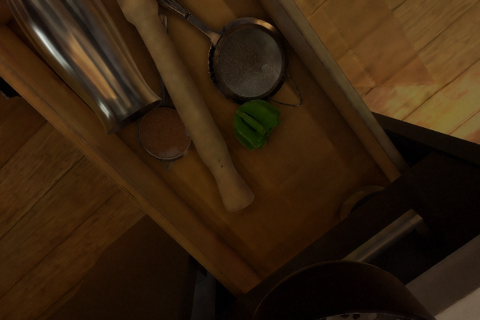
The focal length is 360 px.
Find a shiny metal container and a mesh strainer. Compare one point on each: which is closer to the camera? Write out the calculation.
Shiny metal container: pixel (87, 23), depth ≈ 35.3 cm
Mesh strainer: pixel (243, 61), depth ≈ 39.4 cm
Compare the depths: 35.3 < 39.4
Closer to the camera: shiny metal container
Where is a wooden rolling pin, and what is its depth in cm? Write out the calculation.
Pixel: (230, 189)
Edges: (175, 107), (199, 94)
Span in pixels = sqrt((199 - 175)^2 + (107 - 94)^2) = 27 px
Actual span ≈ 3.4 cm
Depth = focal length * actual span / span in pixels = 360 * 3.4 / 27 = 45.3 cm
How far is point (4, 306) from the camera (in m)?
1.24
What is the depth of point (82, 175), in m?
1.09
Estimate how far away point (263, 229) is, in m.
0.53
